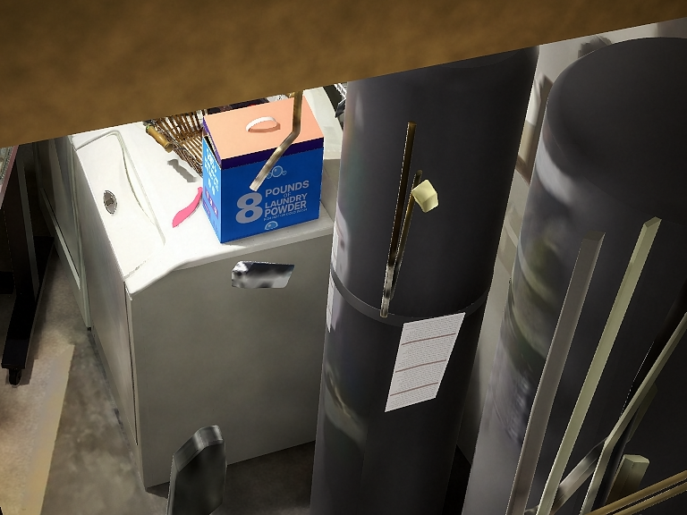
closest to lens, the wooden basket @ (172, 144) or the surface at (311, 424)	the wooden basket @ (172, 144)
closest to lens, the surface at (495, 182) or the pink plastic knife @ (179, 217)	the surface at (495, 182)
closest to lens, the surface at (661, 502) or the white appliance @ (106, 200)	the surface at (661, 502)
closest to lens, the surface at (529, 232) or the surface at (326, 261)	the surface at (529, 232)
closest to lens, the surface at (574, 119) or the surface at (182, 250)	the surface at (574, 119)
